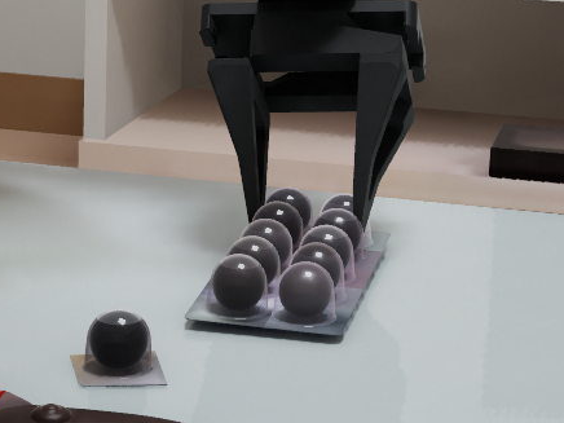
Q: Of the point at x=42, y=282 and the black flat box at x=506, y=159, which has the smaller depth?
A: the point at x=42, y=282
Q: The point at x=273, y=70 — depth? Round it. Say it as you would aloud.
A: ninety centimetres
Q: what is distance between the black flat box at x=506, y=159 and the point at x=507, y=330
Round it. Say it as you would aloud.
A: one hundred sixty-six centimetres
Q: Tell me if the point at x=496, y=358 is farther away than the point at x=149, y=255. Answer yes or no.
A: no
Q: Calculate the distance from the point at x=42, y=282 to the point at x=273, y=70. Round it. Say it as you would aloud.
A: fifteen centimetres
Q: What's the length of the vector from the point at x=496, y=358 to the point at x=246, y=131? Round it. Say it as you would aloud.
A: eighteen centimetres
